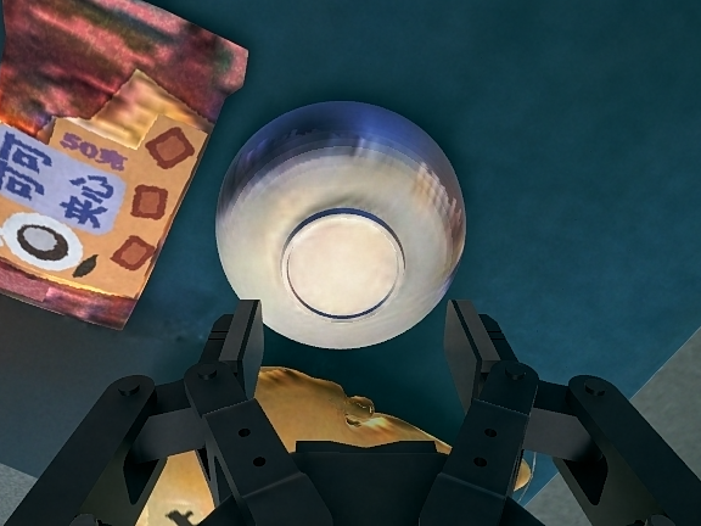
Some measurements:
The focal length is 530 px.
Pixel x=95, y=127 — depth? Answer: 22.0 cm
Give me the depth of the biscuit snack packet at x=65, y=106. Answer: 21.7 cm
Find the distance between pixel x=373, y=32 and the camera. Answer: 22.6 cm
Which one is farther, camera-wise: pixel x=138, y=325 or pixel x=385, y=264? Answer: Pixel x=138, y=325
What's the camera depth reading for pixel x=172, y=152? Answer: 23.2 cm
